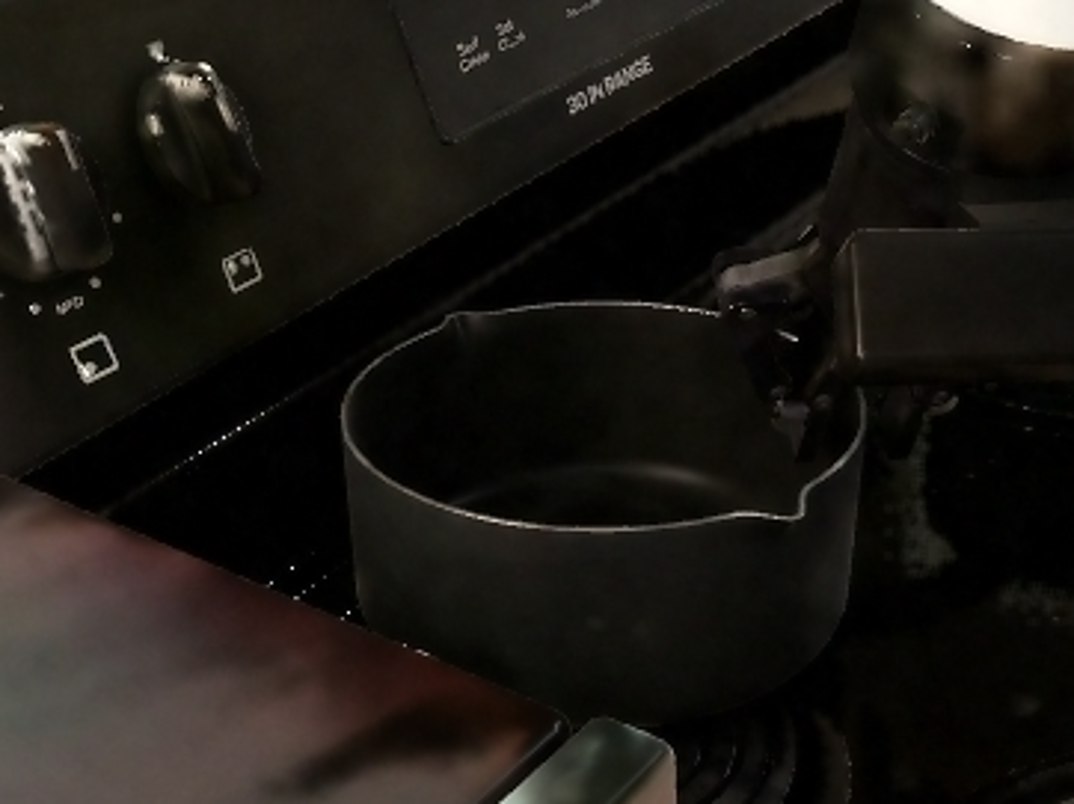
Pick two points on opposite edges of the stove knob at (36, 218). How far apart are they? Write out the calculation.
Physical size ~ 4.8 cm
Opposite edges: (18, 125), (49, 278)
Apparent size = sqrt((49 - 18)**2 + (278 - 125)**2) = 156 px
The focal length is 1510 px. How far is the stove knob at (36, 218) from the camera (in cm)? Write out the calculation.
Depth = focal length * physical size / apparent size = 1510 * 4.8 / 156 = 46.5 cm
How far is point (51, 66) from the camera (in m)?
0.499
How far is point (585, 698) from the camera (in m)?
0.539
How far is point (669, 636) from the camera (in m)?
0.526
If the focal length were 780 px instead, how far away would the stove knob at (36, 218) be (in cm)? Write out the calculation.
Depth = focal length * physical size / apparent size = 780 * 4.8 / 156 = 24.0 cm
